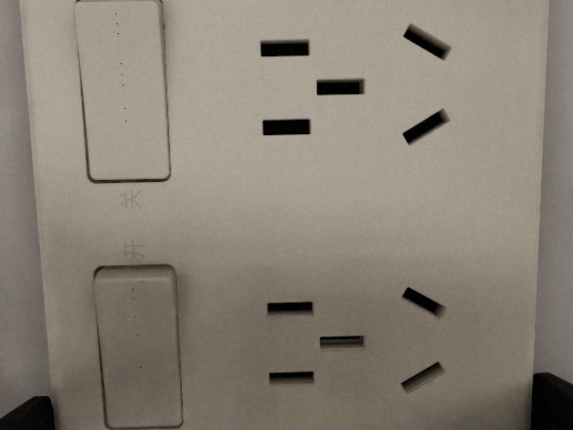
| the surface at (491, 48) depth (from camera) | 10.1 cm. |
| the surface at (415, 230) camera distance | 10.5 cm. |
| camera range to the surface at (296, 422) | 10.9 cm. |
| the surface at (190, 313) z-depth | 10.6 cm. |
| the surface at (155, 89) observed depth | 9.9 cm. |
| the surface at (342, 114) distance from viewpoint | 10.2 cm. |
| estimated depth of the surface at (241, 209) | 10.4 cm. |
